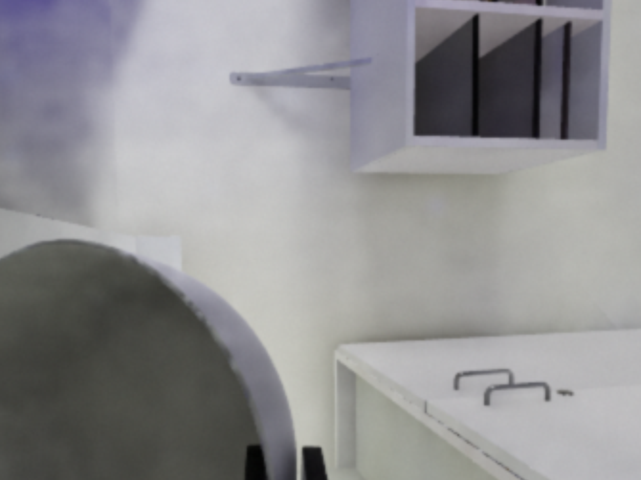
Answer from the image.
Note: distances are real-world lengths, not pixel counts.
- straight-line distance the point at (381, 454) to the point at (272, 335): 367 millimetres
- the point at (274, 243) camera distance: 1162 millimetres
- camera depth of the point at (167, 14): 1103 millimetres
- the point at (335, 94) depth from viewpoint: 1212 millimetres
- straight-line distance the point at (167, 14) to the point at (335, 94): 432 millimetres
